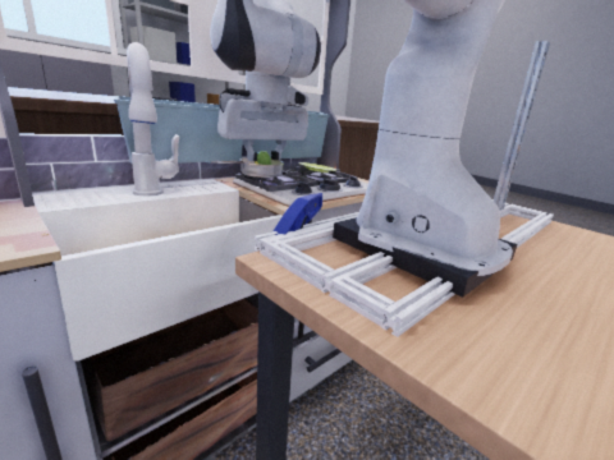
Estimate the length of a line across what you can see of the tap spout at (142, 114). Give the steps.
True span ≈ 18.9 cm
Edges: (140, 43), (144, 154)
Span in the image = √((144 − 140)² + (154 − 43)²) = 111 px
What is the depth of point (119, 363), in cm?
67.1
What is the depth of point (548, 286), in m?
0.43
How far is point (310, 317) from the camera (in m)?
0.34
